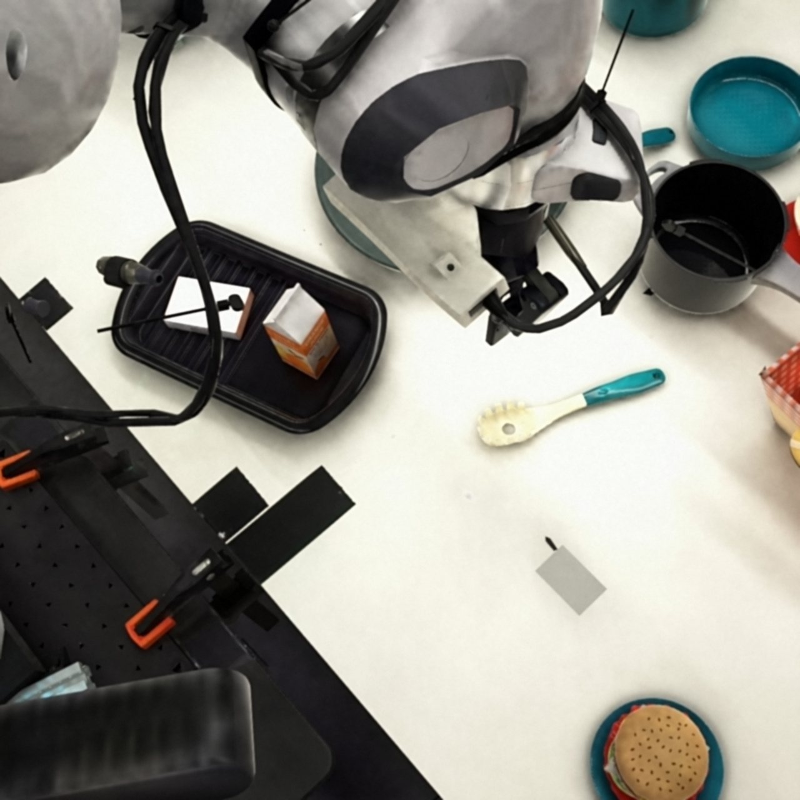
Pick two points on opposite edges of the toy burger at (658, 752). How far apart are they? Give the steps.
Physical span ≈ 7.9 cm
Edge pixels: (604, 752), (708, 752)
Span in pixels = 708 − 604 = 104 px
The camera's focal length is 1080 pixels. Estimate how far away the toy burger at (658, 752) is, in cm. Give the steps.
Depth = focal length × physical span / span in pixels = 1080 × 7.9 / 104 = 82.0 cm
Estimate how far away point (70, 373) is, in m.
1.911
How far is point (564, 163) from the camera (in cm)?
64.4
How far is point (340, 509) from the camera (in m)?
0.933
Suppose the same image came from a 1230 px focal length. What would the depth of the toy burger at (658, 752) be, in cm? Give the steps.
Depth = focal length × physical span / span in pixels = 1230 × 7.9 / 104 = 93.4 cm
